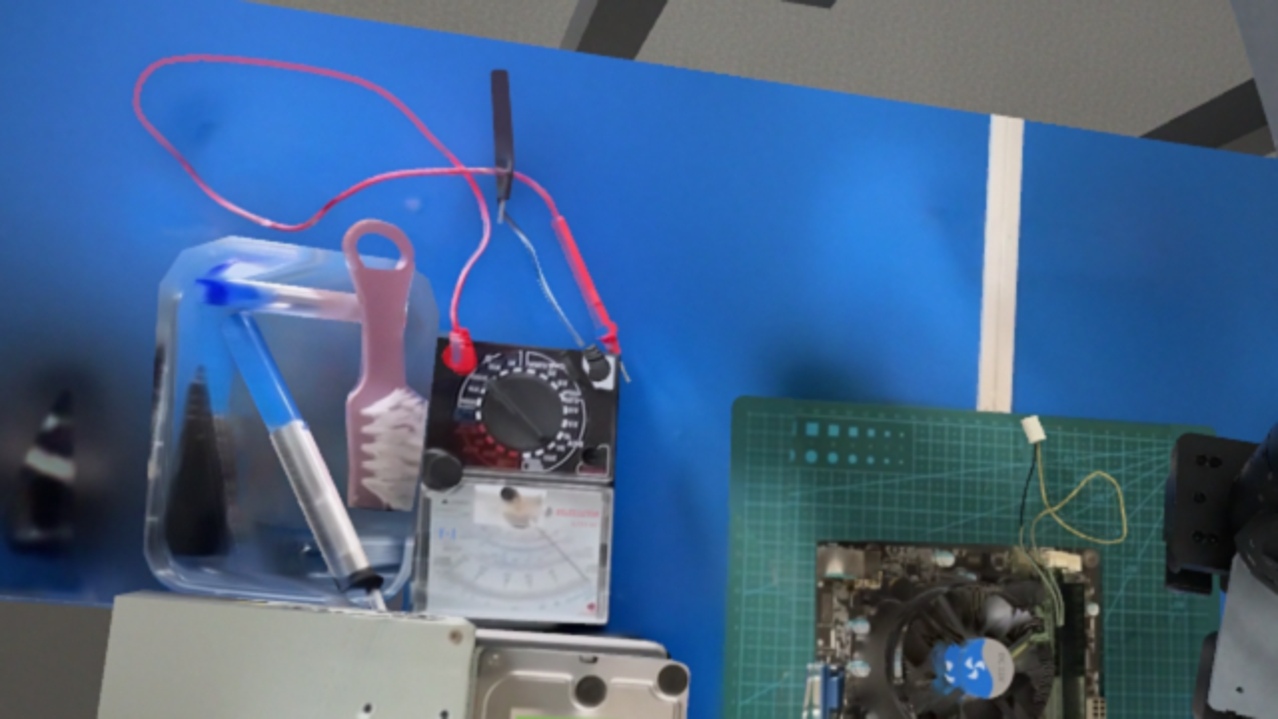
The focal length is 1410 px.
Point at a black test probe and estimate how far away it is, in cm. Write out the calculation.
Location: (502, 152)
Edge pixels: (500, 69), (506, 199)
Size in the image = √((506 - 500)² + (199 - 69)²) = 130 px
Physical size ≈ 7.3 cm
Distance from the camera = focal length · physical size / size in the image = 1410 · 7.3 / 130 = 79.2 cm
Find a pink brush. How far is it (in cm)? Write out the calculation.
Location: (374, 478)
Edge pixels: (382, 221), (388, 511)
Size in the image = √((388 - 382)² + (511 - 221)²) = 290 px
Physical size ≈ 14.8 cm
Distance from the camera = focal length · physical size / size in the image = 1410 · 14.8 / 290 = 72.0 cm
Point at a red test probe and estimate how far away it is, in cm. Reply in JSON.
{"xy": [586, 284], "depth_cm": 76.9}
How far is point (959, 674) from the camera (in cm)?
73.6
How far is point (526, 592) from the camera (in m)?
0.73
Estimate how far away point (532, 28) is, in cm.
154.5
